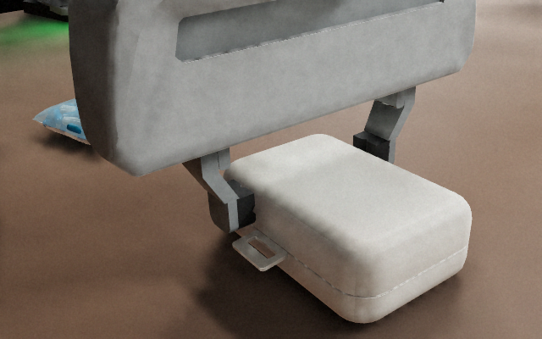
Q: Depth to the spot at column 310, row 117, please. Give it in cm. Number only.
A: 24.0
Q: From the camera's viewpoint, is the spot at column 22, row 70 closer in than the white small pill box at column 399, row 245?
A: No
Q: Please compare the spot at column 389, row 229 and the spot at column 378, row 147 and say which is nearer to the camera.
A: spot at column 389, row 229
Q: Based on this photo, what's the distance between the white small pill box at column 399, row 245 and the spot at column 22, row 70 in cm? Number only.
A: 50.7
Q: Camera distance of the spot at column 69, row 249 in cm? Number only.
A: 28.2
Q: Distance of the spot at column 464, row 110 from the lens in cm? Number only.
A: 43.4
